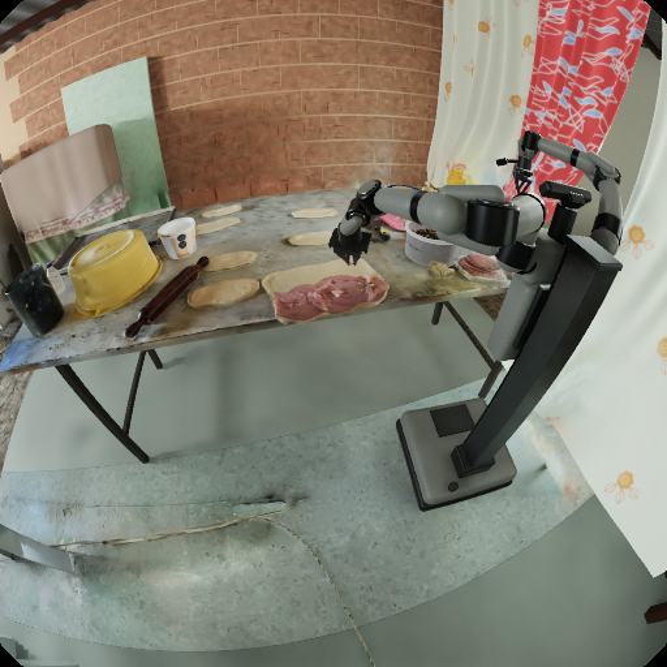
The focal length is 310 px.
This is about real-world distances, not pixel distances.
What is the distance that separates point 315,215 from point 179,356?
1368 mm

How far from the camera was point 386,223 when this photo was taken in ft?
3.921

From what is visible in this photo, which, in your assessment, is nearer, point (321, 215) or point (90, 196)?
point (321, 215)

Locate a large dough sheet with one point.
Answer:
(361, 270)

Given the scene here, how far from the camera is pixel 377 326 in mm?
2156

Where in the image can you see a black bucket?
(35, 287)

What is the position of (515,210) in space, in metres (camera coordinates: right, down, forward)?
(0.271, -0.184, 0.389)

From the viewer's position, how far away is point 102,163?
4.393 ft

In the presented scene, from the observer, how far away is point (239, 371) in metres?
1.861

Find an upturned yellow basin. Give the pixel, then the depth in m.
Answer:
(128, 276), 0.826 m

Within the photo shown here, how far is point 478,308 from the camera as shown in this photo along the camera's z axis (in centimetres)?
230.9

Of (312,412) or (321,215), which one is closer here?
(321,215)

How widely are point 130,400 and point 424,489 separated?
1.477 metres

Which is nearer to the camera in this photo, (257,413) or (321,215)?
(321,215)

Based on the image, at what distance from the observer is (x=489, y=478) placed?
114.9 centimetres

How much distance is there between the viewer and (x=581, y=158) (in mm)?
635

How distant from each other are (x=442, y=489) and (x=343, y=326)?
4.241ft

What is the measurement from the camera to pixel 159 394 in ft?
5.634

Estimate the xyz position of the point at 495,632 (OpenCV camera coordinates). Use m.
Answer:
(0.682, 1.257, 0.758)

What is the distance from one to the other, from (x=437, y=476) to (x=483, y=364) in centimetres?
97.5
